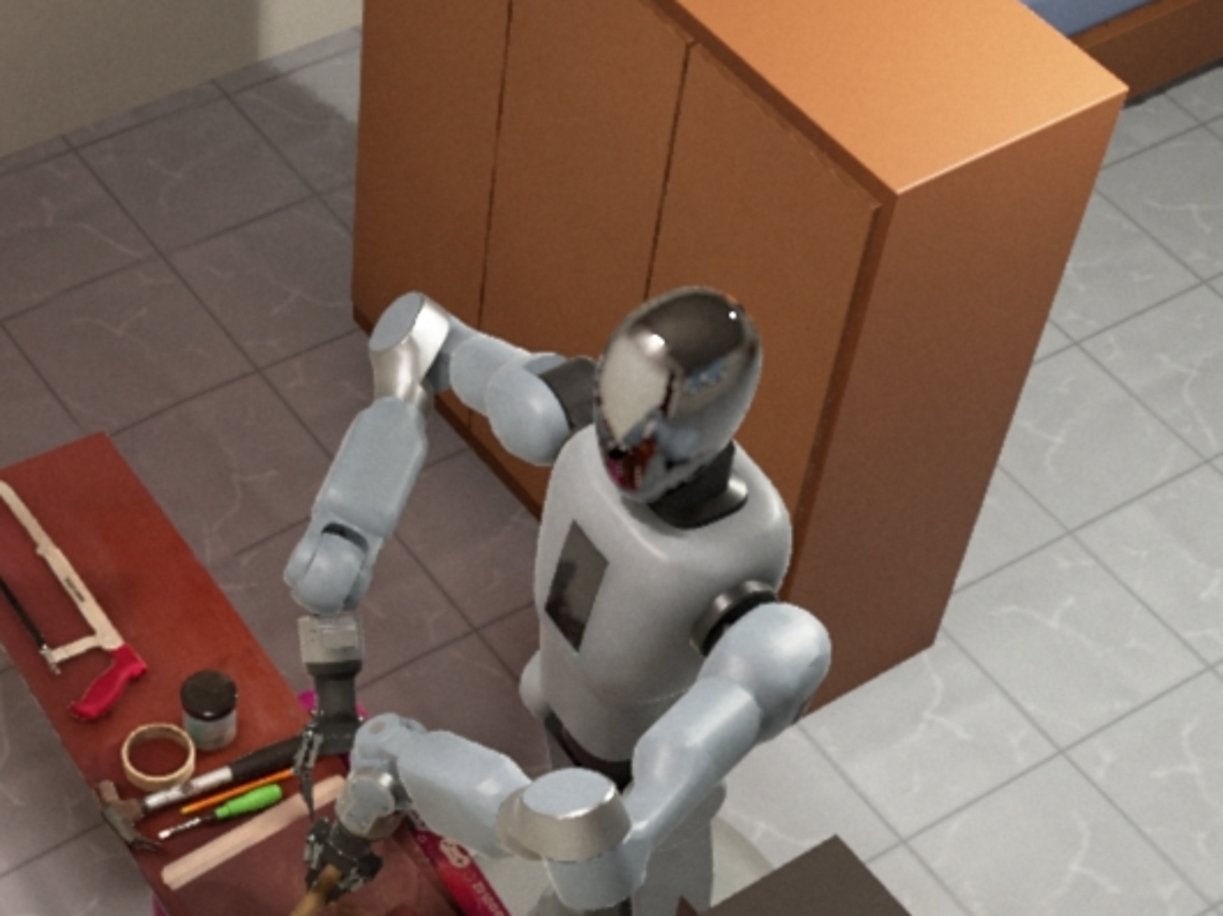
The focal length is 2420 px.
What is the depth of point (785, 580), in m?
3.669
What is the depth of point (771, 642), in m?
2.471
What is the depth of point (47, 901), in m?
3.717
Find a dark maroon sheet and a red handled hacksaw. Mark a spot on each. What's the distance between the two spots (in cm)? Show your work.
Dark maroon sheet: pixel (227, 910), depth ≈ 291.7 cm
Red handled hacksaw: pixel (125, 667), depth ≈ 311.3 cm
Gap across the image ≈ 32.8 cm
Depth gap = 311.3 - 291.7 = 19.6 cm
Distance = √(gap across the image² + depth gap²) = √(32.8² + 19.6²) = 38.2 cm
